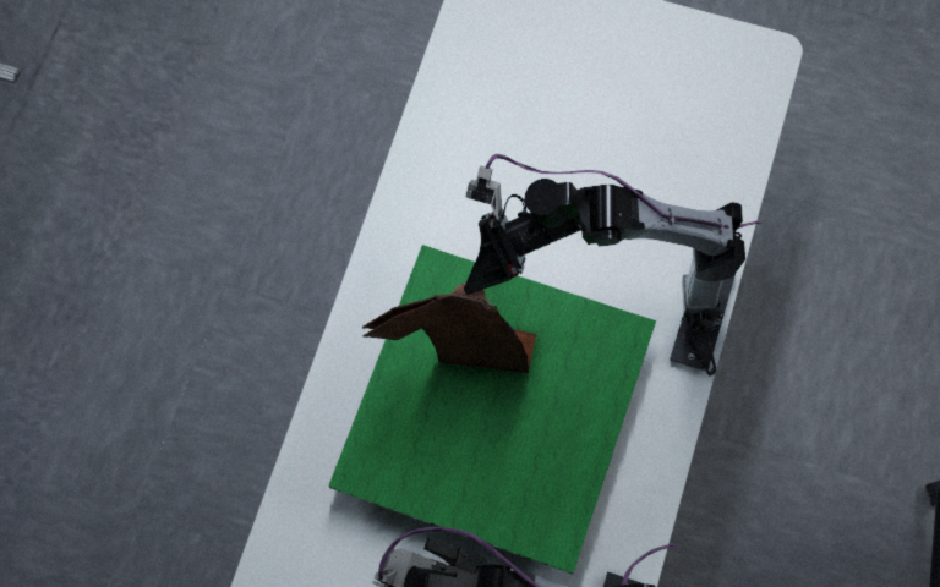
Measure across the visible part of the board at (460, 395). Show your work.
Real span ≈ 45.5 cm
Edge pixels: (374, 367), (614, 447)
Span in the image = sqrt((614 - 374)^2 + (447 - 367)^2) = 253 px
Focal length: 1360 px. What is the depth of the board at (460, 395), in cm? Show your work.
Depth = focal length * real span / span in the image = 1360 * 45.5 / 253 = 244.6 cm
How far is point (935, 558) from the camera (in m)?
2.686
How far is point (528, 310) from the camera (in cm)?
249.1
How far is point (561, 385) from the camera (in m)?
2.445
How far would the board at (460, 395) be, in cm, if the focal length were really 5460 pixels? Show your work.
Depth = focal length * real span / span in the image = 5460 * 45.5 / 253 = 981.9 cm
